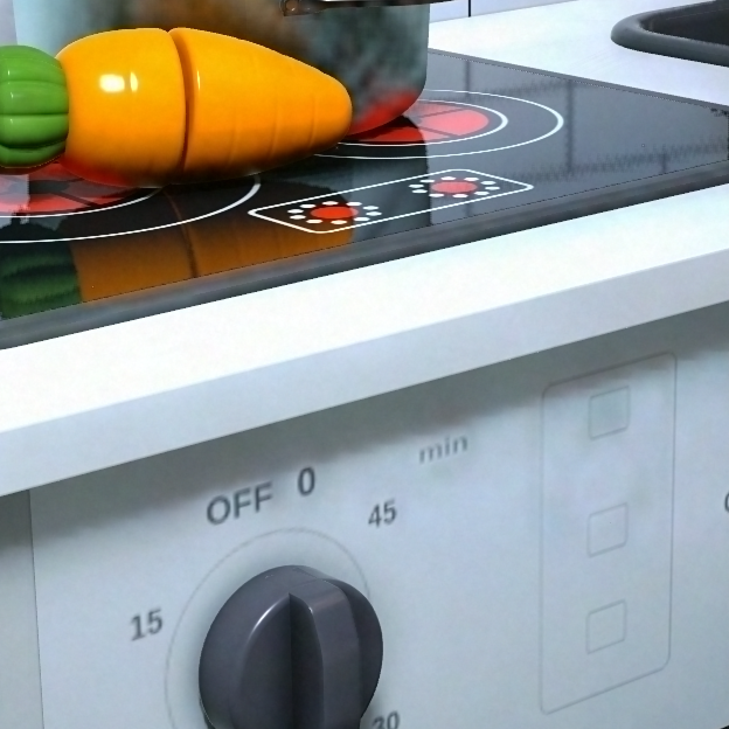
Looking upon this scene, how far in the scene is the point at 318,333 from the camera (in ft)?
1.60

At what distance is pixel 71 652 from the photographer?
0.47m

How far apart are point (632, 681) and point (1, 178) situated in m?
0.20

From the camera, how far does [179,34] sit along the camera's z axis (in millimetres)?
587

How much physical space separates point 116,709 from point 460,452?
0.10 metres

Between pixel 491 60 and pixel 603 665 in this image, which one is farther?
pixel 491 60

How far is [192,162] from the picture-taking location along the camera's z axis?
1.911 feet

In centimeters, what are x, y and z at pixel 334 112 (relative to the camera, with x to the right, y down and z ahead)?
(-0.7, -6.1, 59.8)

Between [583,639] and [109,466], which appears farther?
[583,639]

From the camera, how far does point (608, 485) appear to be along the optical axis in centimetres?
55.6

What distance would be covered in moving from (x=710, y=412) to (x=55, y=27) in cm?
19.6

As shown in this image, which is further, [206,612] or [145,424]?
[206,612]

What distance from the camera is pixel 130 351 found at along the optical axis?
0.48 meters

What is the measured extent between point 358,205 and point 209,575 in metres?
0.12

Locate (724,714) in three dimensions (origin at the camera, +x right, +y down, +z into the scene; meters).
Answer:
(0.088, 0.085, 0.601)

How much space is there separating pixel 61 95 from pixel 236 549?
0.14 metres

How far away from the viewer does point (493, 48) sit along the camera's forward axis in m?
0.79

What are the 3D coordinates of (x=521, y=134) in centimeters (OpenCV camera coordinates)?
(4.1, -6.0, 64.7)

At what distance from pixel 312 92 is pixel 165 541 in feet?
0.51

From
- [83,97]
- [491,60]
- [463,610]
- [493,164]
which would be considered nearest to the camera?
[463,610]

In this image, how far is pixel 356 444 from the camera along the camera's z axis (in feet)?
1.66

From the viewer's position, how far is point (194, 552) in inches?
19.05

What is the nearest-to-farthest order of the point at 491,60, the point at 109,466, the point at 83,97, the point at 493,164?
the point at 109,466 → the point at 83,97 → the point at 493,164 → the point at 491,60
